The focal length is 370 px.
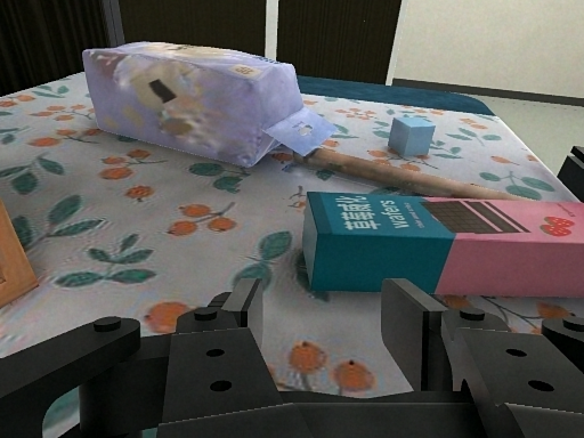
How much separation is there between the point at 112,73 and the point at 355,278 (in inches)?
13.13

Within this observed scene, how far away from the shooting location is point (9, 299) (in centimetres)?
20.8

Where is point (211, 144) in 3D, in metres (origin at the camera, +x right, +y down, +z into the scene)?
(-0.082, -0.076, 0.379)

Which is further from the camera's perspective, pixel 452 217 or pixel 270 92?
pixel 270 92

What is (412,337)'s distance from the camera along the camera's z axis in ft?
0.31

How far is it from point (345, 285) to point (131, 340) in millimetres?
173

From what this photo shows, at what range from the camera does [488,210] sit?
245 millimetres

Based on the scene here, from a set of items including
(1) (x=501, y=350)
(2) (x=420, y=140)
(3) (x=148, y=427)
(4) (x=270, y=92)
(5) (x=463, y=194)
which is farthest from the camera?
(2) (x=420, y=140)

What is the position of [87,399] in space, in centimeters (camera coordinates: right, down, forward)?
(-3.8, 3.4, 6.9)

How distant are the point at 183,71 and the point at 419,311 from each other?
342 millimetres

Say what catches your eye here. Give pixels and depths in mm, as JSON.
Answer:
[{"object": "purple tissue pack", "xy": [169, 98], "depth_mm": 372}, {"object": "light blue cube block", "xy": [410, 132], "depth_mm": 417}]

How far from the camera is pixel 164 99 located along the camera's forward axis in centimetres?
37.4

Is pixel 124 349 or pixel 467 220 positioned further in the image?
pixel 467 220

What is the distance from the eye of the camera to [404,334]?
101 mm

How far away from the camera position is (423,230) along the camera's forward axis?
0.717 feet

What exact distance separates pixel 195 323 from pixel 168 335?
11mm

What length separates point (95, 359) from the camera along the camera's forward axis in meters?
0.06

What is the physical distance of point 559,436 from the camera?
1.16 inches
